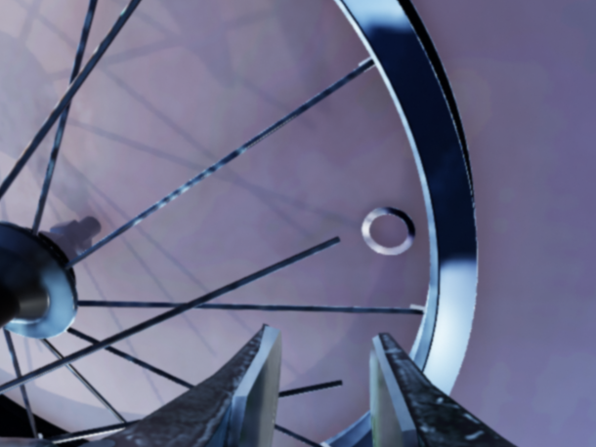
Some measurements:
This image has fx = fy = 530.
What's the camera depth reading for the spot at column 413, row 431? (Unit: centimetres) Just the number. 8.2
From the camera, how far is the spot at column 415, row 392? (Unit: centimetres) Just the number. 9.5
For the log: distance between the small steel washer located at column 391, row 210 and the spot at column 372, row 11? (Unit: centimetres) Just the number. 6.8
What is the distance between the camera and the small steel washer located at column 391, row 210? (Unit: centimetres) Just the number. 17.4
